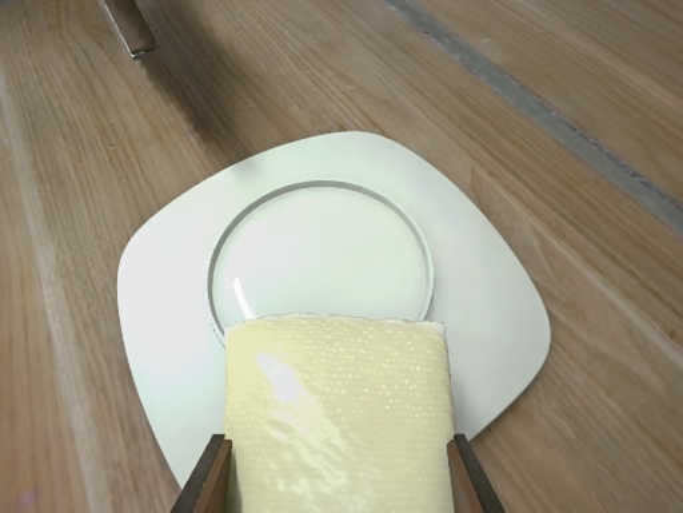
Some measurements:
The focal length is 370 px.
Query: whether the point at [399, 346] is farther from the viewer than the point at [548, 408]
True or false?
Result: false
Query: Let me know the depth of the point at [194, 278]. Use m. Leave out the unit.
Result: 0.202
Query: Guess how far the point at [572, 433] is from the lens. Use m. Leave out the unit.
Result: 0.179
